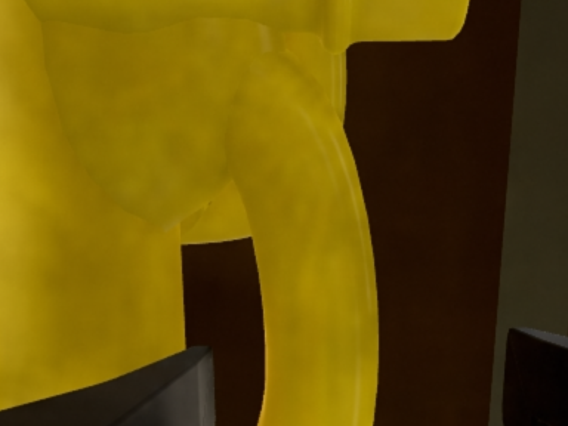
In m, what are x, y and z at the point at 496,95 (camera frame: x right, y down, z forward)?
(0.124, -0.068, 0.495)

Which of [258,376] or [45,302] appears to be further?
[258,376]

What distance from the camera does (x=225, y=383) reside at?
22.67 inches

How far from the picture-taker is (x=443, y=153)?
50.9 cm

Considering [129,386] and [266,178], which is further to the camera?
[266,178]

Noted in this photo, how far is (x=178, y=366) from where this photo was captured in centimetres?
10.0

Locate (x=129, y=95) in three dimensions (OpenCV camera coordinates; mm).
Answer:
(-21, -16, 118)

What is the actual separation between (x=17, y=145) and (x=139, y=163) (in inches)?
0.69

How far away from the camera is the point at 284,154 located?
128 mm

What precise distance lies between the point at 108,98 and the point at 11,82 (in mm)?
13

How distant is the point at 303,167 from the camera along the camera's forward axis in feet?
0.421

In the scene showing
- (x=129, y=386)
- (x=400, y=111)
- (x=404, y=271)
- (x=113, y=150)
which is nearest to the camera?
(x=129, y=386)

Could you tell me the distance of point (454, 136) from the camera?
505 millimetres

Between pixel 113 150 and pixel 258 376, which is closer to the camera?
pixel 113 150

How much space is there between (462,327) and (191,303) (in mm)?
175

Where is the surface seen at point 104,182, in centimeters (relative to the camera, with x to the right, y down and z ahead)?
(-2.6, -0.4, 12.4)

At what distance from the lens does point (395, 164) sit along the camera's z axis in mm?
513

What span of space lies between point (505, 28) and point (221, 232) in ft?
0.927

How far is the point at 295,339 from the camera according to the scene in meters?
0.137

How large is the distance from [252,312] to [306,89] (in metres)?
0.434

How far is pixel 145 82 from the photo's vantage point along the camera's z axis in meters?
0.118

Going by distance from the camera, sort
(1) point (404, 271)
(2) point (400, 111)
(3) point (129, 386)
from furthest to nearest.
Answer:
(1) point (404, 271)
(2) point (400, 111)
(3) point (129, 386)
